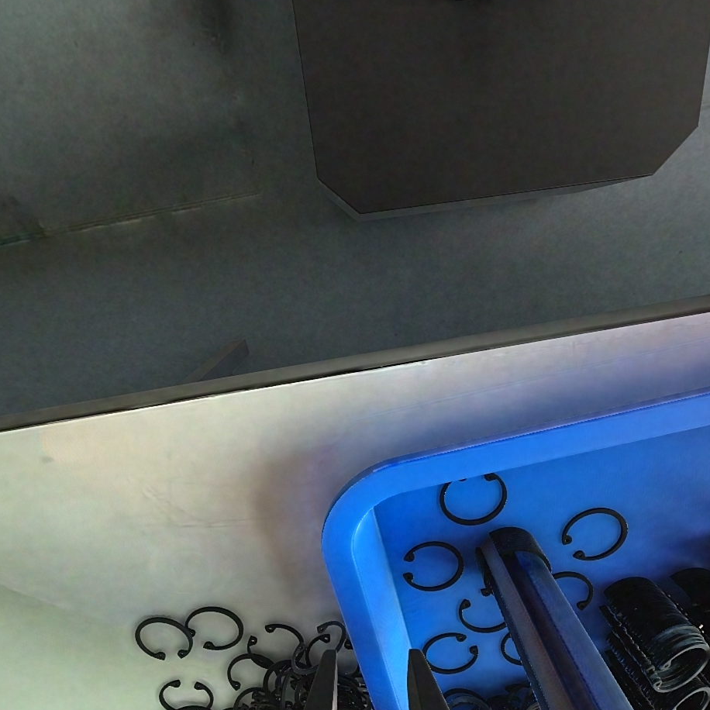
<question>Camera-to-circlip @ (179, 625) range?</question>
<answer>220 millimeters</answer>
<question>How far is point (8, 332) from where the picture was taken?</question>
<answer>911 millimeters</answer>
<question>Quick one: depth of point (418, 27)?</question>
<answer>531 millimeters</answer>
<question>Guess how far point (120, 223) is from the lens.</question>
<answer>840 millimeters</answer>
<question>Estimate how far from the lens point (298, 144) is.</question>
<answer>797 millimeters</answer>
